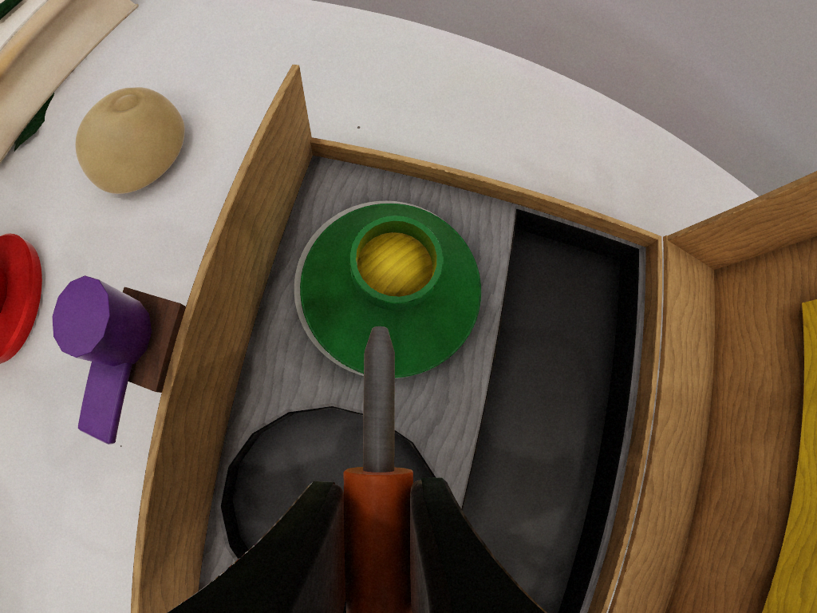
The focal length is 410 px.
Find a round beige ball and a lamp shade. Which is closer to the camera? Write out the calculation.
Round beige ball: at (137, 144), depth ≈ 17.7 cm
Lamp shade: at (448, 306), depth ≈ 15.5 cm
Compare the depths: 15.5 < 17.7
Closer: lamp shade
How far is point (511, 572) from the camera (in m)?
0.17
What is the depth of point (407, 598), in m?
0.06
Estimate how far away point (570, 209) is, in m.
0.18
